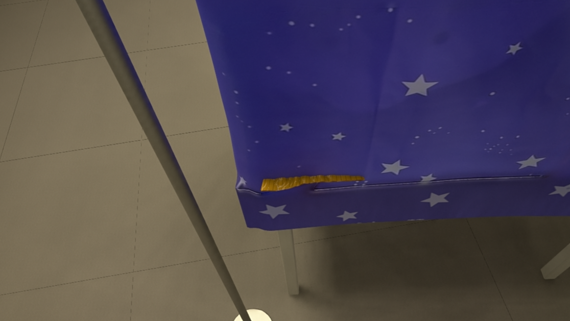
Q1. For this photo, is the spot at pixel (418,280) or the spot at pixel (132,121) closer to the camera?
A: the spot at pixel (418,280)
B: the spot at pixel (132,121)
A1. A

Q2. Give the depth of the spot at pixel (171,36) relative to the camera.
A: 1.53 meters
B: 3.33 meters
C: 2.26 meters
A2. C

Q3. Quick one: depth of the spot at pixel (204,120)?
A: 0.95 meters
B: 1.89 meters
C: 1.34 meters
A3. B

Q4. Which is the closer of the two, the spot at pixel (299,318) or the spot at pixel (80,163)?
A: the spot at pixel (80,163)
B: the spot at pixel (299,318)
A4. B

